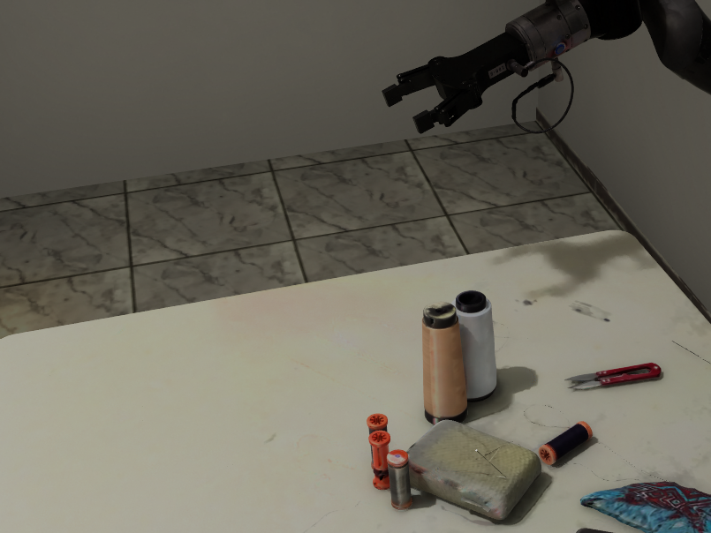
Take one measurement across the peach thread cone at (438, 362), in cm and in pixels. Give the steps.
Actual size ≈ 4.0 cm
Edge pixels: (423, 363), (462, 361)
Apparent size = √((462 − 423)² + (363 − 361)²) = 39 px
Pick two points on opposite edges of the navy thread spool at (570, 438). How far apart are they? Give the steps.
Actual size ≈ 6.0 cm
Edge pixels: (541, 458), (589, 426)
Apparent size = √((589 − 541)² + (458 − 426)²) = 58 px
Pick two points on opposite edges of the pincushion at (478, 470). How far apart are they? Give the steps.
Actual size ≈ 11.9 cm
Edge pixels: (412, 444), (527, 490)
Apparent size = √((527 − 412)² + (490 − 444)²) = 124 px
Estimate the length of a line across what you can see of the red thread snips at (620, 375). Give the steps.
Actual size ≈ 8.7 cm
Edge pixels: (582, 381), (661, 369)
Apparent size = √((661 − 582)² + (381 − 369)²) = 80 px
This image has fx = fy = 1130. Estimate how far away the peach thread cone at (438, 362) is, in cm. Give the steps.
Distance from the camera = focal length × actual size ÷ apparent size = 1130 × 4.0 ÷ 39 = 115.9 cm
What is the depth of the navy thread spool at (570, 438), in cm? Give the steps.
Distance from the camera = focal length × actual size ÷ apparent size = 1130 × 6.0 ÷ 58 = 116.9 cm
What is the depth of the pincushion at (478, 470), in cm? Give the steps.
Distance from the camera = focal length × actual size ÷ apparent size = 1130 × 11.9 ÷ 124 = 108.4 cm
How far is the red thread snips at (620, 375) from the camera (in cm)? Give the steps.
Distance from the camera = focal length × actual size ÷ apparent size = 1130 × 8.7 ÷ 80 = 122.9 cm
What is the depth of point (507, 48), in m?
1.19
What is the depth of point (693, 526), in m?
1.00
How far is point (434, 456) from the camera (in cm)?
106.3
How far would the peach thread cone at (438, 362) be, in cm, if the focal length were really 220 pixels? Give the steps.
Distance from the camera = focal length × actual size ÷ apparent size = 220 × 4.0 ÷ 39 = 22.6 cm
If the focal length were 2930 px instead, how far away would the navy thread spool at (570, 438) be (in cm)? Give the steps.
Distance from the camera = focal length × actual size ÷ apparent size = 2930 × 6.0 ÷ 58 = 303.1 cm
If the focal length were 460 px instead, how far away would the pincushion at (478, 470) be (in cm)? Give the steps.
Distance from the camera = focal length × actual size ÷ apparent size = 460 × 11.9 ÷ 124 = 44.1 cm
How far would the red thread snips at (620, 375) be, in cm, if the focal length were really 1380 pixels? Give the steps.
Distance from the camera = focal length × actual size ÷ apparent size = 1380 × 8.7 ÷ 80 = 150.1 cm
